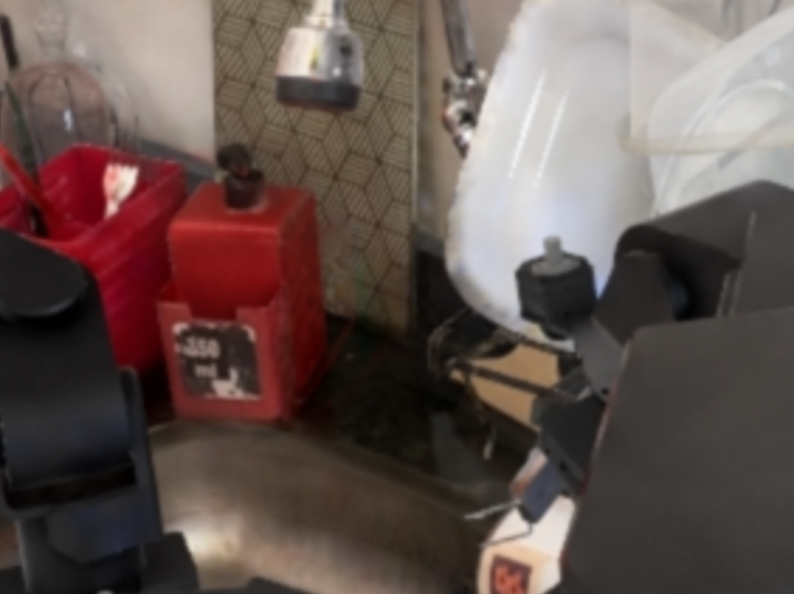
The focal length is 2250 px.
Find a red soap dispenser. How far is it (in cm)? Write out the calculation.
Pixel: (249, 294)
Endpoints: (227, 144), (249, 427)
Size in pixels = sqrt((249 - 227)**2 + (427 - 144)**2) = 284 px
True size ~ 19.1 cm
Depth = focal length * true size / size in pixels = 2250 * 19.1 / 284 = 151.3 cm
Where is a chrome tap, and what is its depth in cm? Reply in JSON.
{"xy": [322, 46], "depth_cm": 129.7}
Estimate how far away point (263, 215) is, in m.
1.506
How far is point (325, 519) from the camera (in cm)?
151.4
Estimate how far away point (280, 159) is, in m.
1.644
